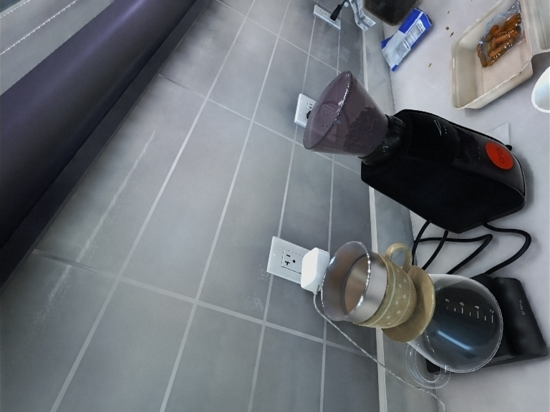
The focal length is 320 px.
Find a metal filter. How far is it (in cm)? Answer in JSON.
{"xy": [362, 288], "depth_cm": 47.3}
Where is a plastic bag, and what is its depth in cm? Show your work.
Position in the image: (499, 44)
Edge pixels: (489, 20), (511, 48)
Span in pixels = √((511 - 489)² + (48 - 20)²) = 36 px
Real span ≈ 7.4 cm
Depth = focal length × real span / span in pixels = 320 × 7.4 / 36 = 65.8 cm
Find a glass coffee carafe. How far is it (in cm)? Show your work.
Position in the image: (452, 334)
Edge pixels: (439, 387), (473, 279)
Span in pixels = √((473 - 439)² + (387 - 279)²) = 113 px
Real span ≈ 15.6 cm
Depth = focal length × real span / span in pixels = 320 × 15.6 / 113 = 44.2 cm
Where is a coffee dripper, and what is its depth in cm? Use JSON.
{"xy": [397, 321], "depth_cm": 41.1}
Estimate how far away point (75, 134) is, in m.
0.427
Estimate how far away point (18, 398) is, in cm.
31.2
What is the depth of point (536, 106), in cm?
41.8
